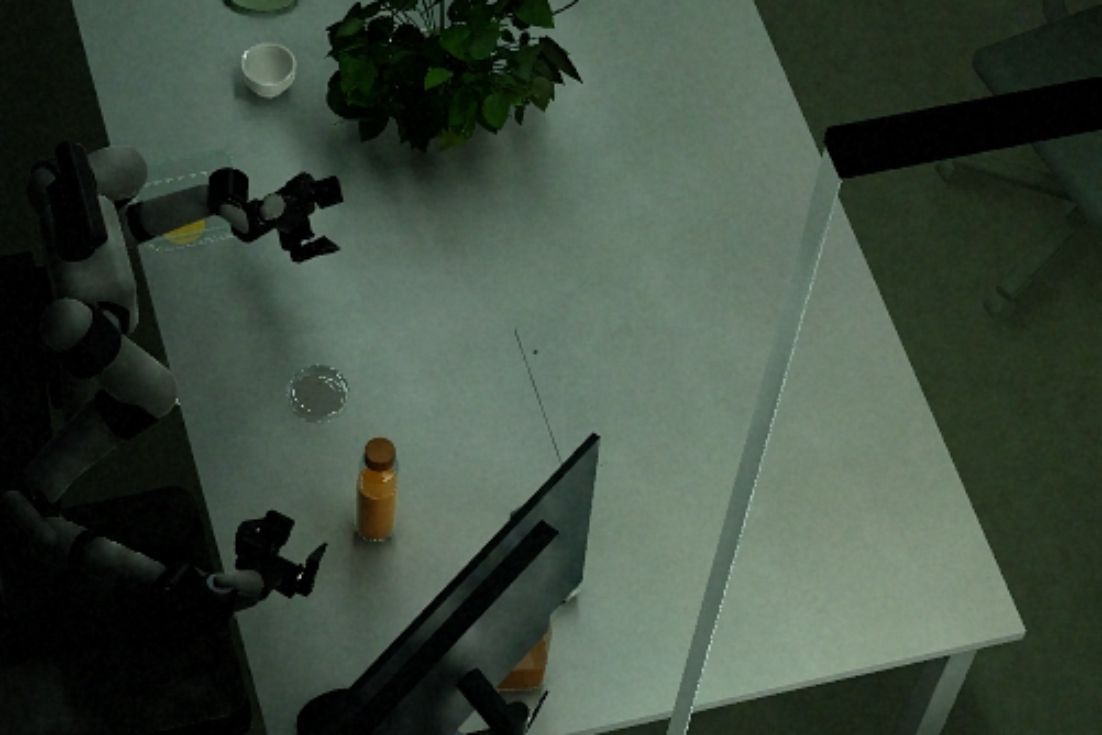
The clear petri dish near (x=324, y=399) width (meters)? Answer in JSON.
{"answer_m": 0.10}

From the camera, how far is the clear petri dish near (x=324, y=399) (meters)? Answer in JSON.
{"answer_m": 4.68}

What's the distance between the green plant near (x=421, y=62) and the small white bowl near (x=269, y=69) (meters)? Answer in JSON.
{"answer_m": 0.40}

